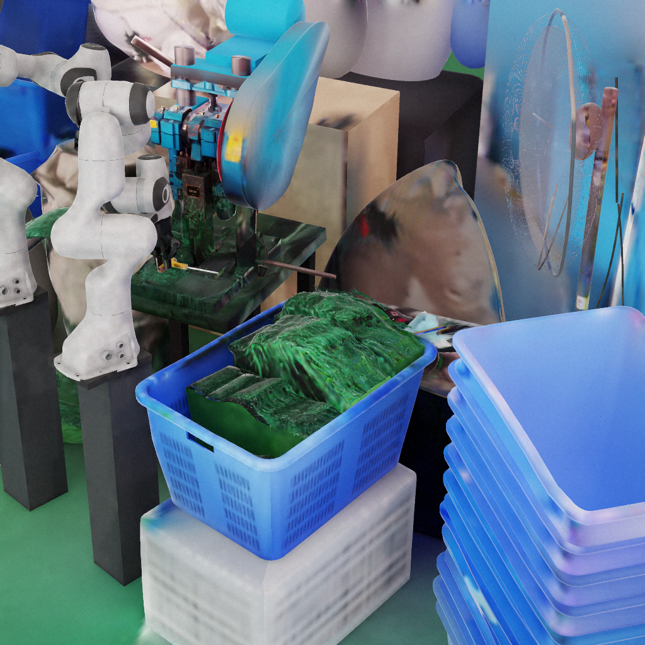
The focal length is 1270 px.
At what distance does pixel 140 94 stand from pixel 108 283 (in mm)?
466

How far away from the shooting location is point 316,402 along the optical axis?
3.15 metres

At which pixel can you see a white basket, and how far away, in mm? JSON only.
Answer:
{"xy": [368, 536], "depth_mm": 3326}

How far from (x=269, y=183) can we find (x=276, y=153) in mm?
87

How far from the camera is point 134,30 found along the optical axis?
4.95m

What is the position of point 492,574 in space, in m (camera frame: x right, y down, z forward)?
(0.366, 0.542, 2.741)

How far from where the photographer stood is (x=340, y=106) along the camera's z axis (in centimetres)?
430.0

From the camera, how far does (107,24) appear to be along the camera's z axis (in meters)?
5.06

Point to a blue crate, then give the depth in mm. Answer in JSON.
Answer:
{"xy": [249, 511], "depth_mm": 3031}

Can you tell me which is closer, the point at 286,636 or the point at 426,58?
the point at 286,636

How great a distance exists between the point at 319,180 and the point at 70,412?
1.13m

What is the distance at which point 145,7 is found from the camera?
16.024 ft

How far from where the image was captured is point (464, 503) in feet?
9.35

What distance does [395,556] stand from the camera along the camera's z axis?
3.49m

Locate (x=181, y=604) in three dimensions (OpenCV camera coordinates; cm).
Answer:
(-36.1, 71.9, 324.4)

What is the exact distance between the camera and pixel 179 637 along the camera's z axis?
3.32m

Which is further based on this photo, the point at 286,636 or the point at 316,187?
the point at 316,187

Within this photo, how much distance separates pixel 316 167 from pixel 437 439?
1.08 m

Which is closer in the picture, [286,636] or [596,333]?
[596,333]
